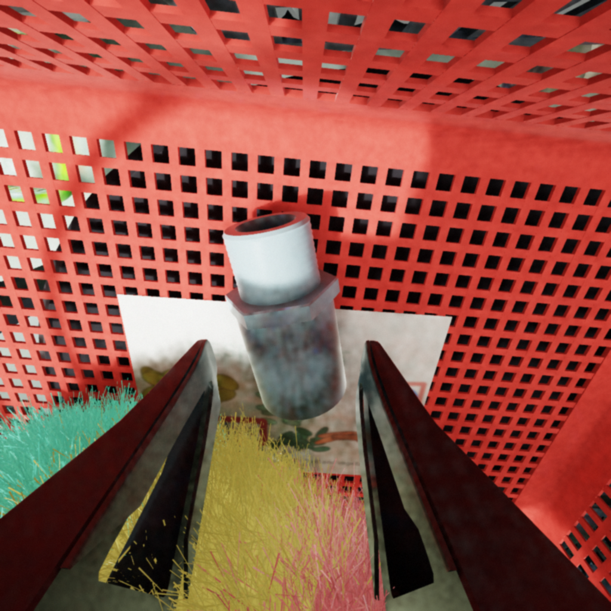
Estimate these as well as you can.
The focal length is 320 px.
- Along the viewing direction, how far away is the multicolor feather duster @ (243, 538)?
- 89 mm
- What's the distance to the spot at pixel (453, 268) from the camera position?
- 113 mm
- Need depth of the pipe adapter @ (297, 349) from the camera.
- 92 mm
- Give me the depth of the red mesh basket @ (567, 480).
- 159 mm
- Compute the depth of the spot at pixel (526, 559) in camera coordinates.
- 43 mm
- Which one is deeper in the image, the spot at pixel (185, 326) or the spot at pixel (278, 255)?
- the spot at pixel (185, 326)
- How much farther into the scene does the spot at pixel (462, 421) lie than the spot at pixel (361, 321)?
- 24 mm
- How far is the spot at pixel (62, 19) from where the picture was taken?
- 49 mm
